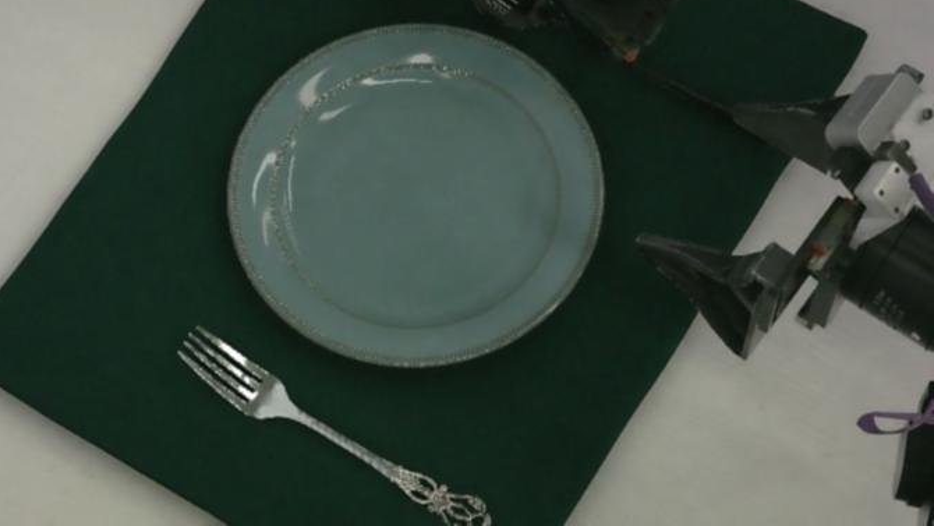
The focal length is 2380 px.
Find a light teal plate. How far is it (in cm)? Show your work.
Location: (384, 131)
Endpoints: (227, 196), (603, 196)
Apparent span = 603 - 227 = 376 px
Real span ~ 22.2 cm
Distance = focal length * real span / apparent span = 2380 * 22.2 / 376 = 140.5 cm
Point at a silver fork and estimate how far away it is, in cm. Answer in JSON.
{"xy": [268, 398], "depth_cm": 137.6}
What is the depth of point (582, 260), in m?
1.383
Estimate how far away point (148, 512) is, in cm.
135.7
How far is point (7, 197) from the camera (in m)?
1.442
